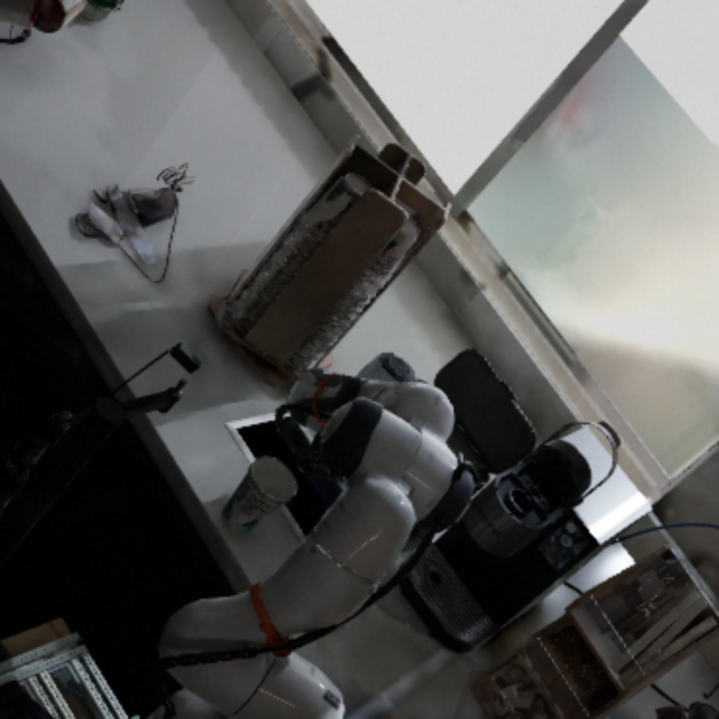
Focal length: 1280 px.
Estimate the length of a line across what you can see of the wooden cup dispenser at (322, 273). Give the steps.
Actual size ~ 51.3 cm
Edges: (247, 360), (420, 161)
Size in the image = sqrt((420 - 247)**2 + (360 - 161)**2) = 264 px
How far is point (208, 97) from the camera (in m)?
3.042
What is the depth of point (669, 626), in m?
2.198
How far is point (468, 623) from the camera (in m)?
2.314
